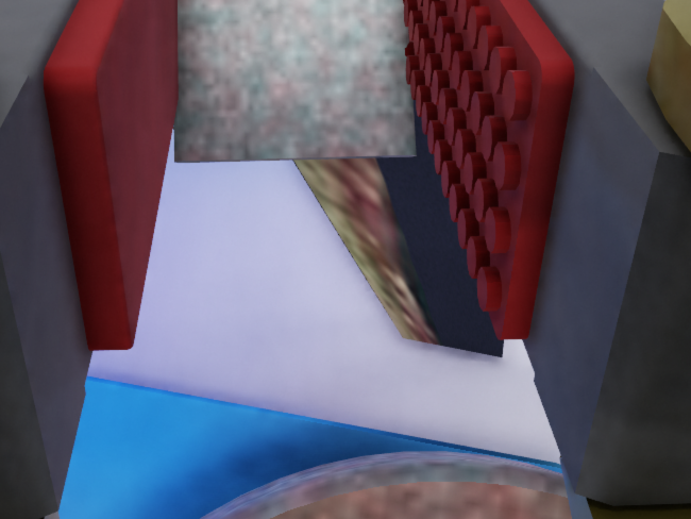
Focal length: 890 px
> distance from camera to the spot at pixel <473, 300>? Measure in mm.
Looks like 179 mm.
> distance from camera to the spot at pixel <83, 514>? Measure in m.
About 0.17 m from the camera.
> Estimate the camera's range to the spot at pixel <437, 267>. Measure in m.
It's about 0.18 m away.
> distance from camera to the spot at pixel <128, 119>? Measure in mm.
About 61 mm from the camera.
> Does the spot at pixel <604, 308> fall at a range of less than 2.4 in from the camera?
Yes.
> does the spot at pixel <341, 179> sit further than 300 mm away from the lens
No.
